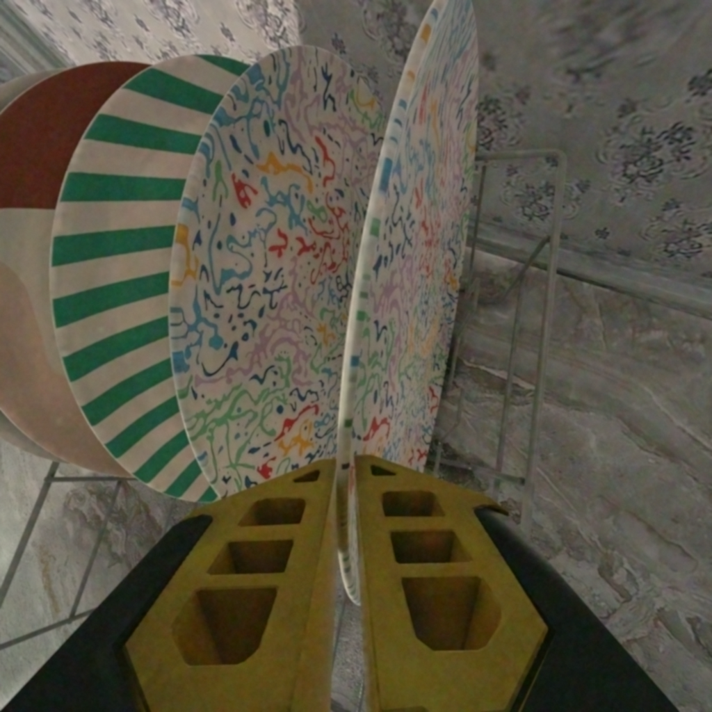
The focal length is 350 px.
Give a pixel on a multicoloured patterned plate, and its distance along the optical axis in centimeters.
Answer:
(404, 391), 17.6 centimeters

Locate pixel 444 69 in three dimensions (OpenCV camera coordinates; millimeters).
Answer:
(33, -105, 128)

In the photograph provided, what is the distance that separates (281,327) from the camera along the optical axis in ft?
0.547

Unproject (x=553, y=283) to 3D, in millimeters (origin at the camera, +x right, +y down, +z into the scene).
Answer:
(112, -41, 198)

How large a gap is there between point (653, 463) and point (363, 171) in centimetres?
29.8

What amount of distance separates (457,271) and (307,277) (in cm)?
14.9

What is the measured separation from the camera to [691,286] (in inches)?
11.98

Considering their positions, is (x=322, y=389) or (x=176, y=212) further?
(x=322, y=389)

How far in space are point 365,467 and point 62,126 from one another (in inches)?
7.88

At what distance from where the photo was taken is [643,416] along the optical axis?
0.888 feet

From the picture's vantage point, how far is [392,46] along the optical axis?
245 millimetres

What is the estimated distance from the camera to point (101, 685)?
0.033 m

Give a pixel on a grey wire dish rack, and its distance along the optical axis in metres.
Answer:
(559, 200), 0.211 metres

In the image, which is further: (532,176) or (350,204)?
(532,176)

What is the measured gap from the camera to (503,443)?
0.232 meters

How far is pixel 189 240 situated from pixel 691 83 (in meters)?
0.269

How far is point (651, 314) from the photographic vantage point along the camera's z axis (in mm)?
289

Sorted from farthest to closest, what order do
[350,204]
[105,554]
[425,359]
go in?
1. [105,554]
2. [425,359]
3. [350,204]

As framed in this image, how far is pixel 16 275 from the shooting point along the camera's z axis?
0.495 feet
